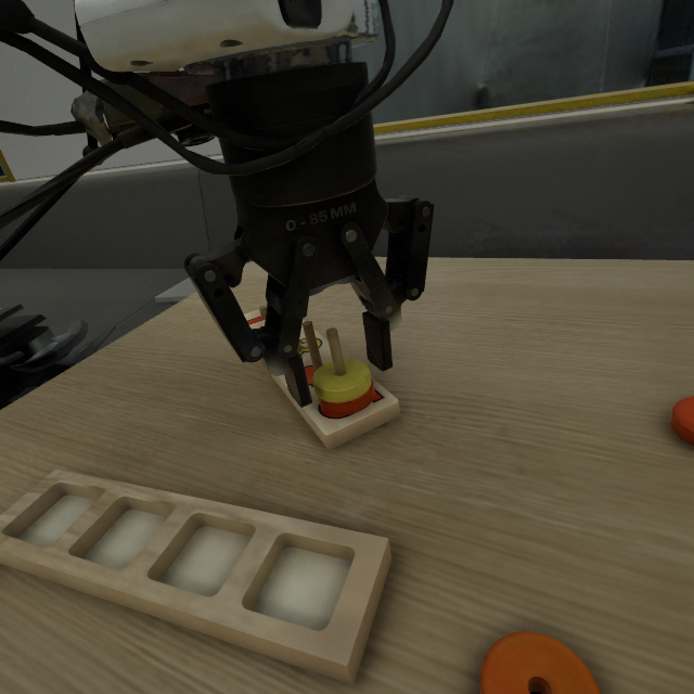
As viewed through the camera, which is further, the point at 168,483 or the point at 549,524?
the point at 168,483

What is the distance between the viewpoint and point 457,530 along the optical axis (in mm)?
215

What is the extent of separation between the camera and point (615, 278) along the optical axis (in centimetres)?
41.6

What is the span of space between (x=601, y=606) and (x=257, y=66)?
0.825ft

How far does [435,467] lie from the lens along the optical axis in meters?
0.252

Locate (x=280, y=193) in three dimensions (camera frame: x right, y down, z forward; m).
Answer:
(-0.029, -0.067, 0.200)

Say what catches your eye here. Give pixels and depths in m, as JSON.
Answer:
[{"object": "wooden tray", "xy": [159, 553], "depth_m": 0.213}, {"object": "yellow disc", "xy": [358, 370], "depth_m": 0.287}, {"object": "red disc", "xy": [347, 407], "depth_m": 0.279}]

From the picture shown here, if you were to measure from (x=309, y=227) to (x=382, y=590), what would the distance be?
172 millimetres

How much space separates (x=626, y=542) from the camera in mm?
197

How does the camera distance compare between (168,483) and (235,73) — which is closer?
(235,73)

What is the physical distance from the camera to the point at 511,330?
36.5cm

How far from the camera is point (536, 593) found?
0.606ft

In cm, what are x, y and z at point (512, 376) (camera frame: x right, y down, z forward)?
(11.4, 2.1, 31.2)

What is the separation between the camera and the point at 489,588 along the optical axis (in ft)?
0.622

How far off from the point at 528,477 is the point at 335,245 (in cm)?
15.8

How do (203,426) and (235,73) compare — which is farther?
(203,426)

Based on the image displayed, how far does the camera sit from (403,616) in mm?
185

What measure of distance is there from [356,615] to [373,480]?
83 mm
